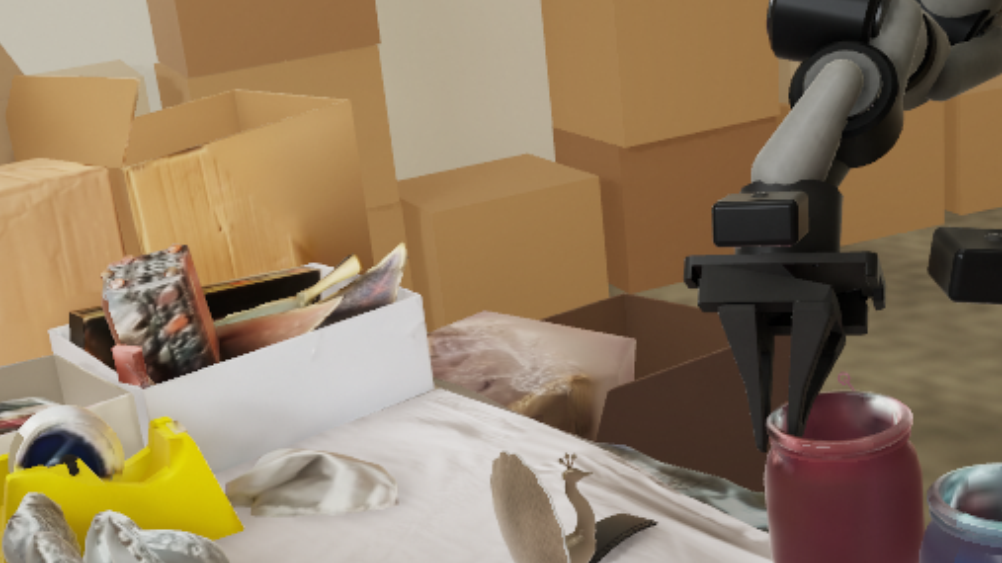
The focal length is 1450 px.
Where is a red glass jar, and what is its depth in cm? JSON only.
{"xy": [835, 528], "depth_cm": 75.9}
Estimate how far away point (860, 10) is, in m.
0.795
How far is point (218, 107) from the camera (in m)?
1.839
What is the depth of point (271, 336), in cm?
133.2
